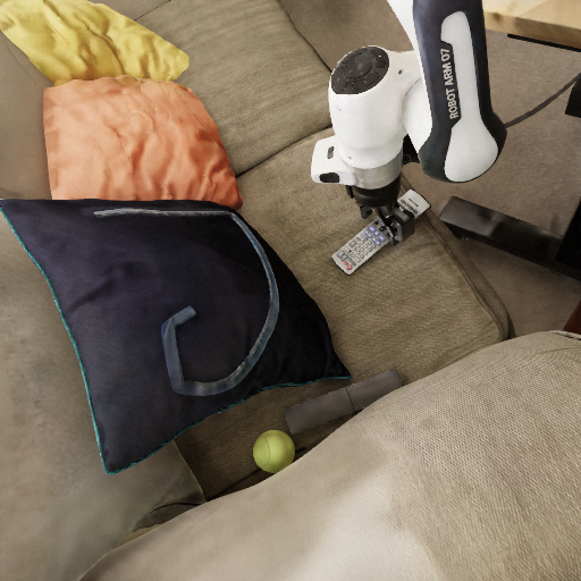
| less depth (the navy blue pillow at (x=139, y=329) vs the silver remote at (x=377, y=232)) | the navy blue pillow |
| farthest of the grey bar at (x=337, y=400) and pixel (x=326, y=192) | pixel (x=326, y=192) |
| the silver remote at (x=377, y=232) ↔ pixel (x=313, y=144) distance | 254 mm |
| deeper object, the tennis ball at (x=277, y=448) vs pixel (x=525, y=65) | pixel (x=525, y=65) |
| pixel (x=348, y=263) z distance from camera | 889 mm |
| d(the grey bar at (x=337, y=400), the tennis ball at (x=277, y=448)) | 118 mm |
